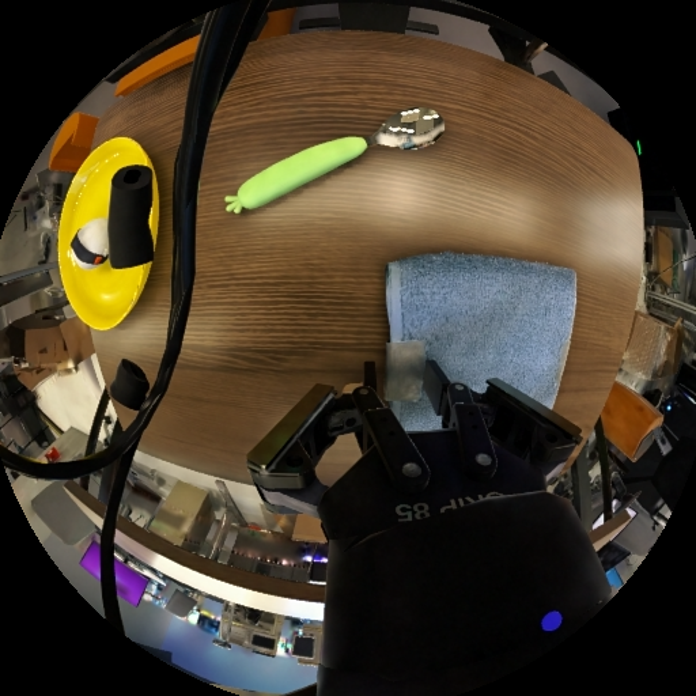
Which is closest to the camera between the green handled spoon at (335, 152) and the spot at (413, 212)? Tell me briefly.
the green handled spoon at (335, 152)
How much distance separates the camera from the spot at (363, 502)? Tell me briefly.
About 7 centimetres from the camera.
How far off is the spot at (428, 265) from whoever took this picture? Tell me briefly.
Somewhere near 15 centimetres.
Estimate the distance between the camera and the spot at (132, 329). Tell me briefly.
Roughly 18 centimetres from the viewpoint.
